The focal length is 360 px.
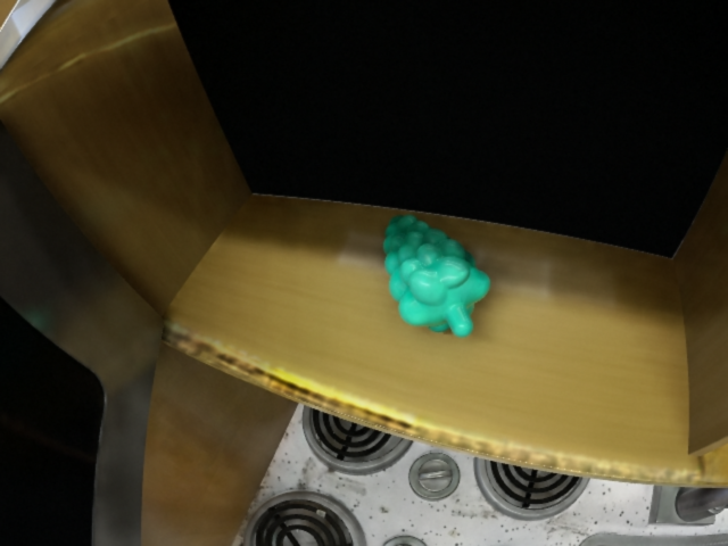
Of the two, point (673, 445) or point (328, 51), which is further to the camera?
point (328, 51)

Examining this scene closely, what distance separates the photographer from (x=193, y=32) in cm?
16.8

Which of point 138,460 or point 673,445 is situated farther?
point 138,460

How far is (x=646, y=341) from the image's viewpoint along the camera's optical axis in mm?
142

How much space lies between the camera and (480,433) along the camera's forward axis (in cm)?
13.7

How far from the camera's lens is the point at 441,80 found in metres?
0.152

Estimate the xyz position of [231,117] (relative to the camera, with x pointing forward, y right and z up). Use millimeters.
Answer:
(217, -89, 104)

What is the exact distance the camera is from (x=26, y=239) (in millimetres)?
104

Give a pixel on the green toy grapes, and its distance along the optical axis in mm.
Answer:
(425,278), 147 mm

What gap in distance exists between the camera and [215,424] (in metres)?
0.276

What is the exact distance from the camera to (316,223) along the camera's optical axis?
23.7cm

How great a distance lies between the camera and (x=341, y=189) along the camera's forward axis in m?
0.237

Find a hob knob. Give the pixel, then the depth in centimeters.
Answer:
[435,479], 32.1 centimeters

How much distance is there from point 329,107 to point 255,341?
0.443 feet

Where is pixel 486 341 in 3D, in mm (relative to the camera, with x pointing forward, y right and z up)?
(163, 58, -33)

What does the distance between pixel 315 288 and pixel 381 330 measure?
0.048 m

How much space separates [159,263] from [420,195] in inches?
6.64

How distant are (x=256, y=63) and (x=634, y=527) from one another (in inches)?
20.62

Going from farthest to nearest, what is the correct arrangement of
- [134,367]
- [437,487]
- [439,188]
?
[437,487], [439,188], [134,367]
